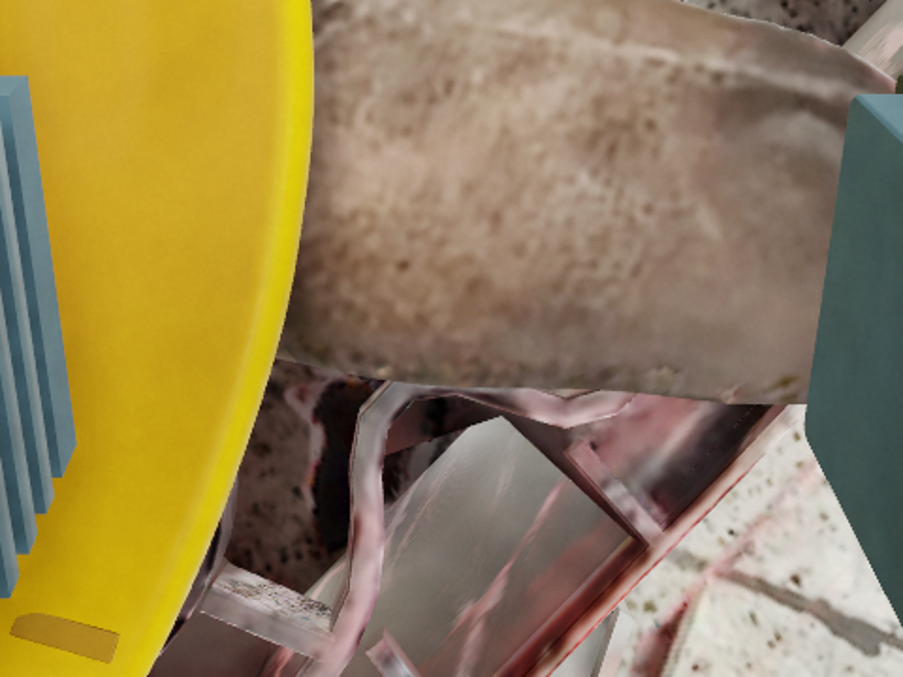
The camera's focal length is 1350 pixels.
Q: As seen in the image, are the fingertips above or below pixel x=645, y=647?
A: In the image, the fingertips are above pixel x=645, y=647.
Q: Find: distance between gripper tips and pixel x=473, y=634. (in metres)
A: I'd put it at 0.099 m.
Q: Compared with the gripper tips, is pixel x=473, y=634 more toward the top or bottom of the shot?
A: Pixel x=473, y=634 is closer to the bottom edge than the gripper tips.
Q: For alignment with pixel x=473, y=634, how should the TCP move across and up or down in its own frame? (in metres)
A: Go 0.005 m right and 0.077 m down.
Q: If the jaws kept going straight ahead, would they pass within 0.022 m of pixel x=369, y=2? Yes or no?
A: Yes.
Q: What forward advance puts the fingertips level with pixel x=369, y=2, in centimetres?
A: 3.9 cm.
